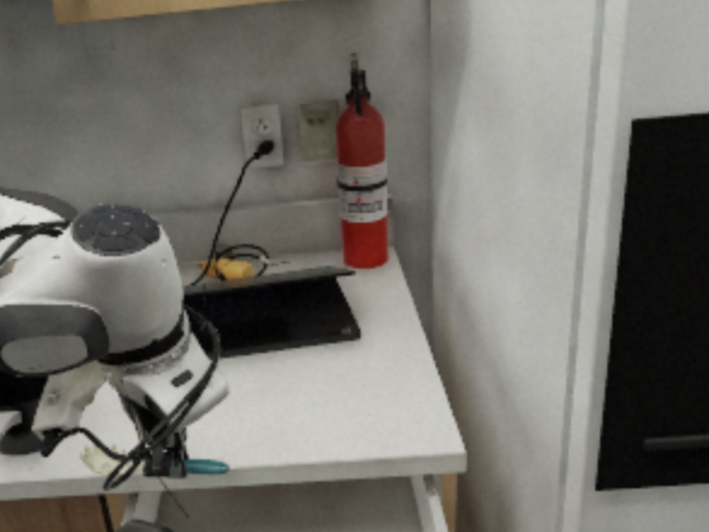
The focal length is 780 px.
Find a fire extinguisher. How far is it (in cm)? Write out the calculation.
Location: (369, 250)
Edge pixels: (358, 68), (364, 268)
Apparent size = sqrt((364 - 358)^2 + (268 - 68)^2) = 200 px
Real size: about 35.0 cm
Distance from the camera = focal length * real size / apparent size = 780 * 35.0 / 200 = 136.5 cm
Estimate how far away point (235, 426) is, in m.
1.01
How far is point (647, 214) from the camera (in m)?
0.62
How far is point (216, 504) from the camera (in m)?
1.12
